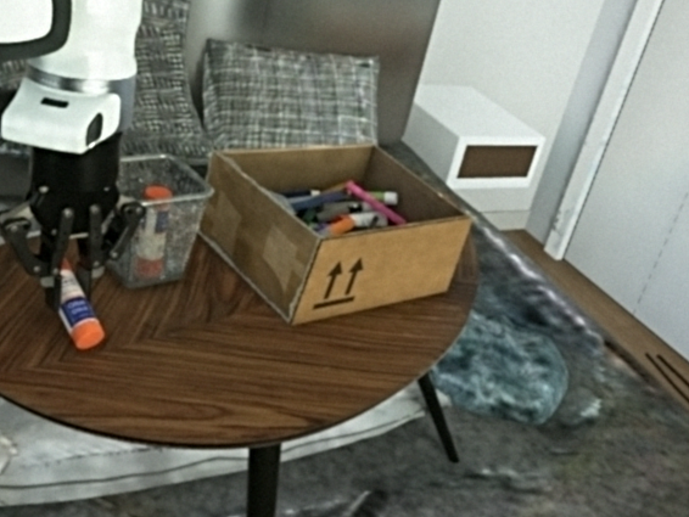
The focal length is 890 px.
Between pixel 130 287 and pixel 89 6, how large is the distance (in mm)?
327

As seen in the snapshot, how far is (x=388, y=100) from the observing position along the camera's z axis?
267.6cm

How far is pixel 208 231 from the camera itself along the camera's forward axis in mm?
1029

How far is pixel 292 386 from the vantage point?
84.1 cm

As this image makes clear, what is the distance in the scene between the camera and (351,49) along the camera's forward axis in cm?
252.0

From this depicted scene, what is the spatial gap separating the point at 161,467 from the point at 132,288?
1.478 feet

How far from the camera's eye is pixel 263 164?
41.17 inches

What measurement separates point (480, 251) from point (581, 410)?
63.5 centimetres

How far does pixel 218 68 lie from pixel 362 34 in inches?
18.13

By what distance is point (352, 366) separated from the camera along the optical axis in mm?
889

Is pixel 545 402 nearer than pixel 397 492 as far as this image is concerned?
No

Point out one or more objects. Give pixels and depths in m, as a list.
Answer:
- brown cardboard box (250, 180): 0.955 m
- glue stick (87, 326): 0.798 m

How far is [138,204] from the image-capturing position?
0.817 meters

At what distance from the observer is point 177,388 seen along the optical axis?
0.801 m

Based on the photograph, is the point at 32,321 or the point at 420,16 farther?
the point at 420,16

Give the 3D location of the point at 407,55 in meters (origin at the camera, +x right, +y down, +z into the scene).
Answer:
(0.184, -0.598, 2.619)

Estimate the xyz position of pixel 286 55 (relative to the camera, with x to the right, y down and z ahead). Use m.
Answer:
(-0.154, -0.542, 2.372)

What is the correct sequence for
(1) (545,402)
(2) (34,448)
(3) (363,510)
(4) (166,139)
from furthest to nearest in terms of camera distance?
1. (4) (166,139)
2. (1) (545,402)
3. (3) (363,510)
4. (2) (34,448)
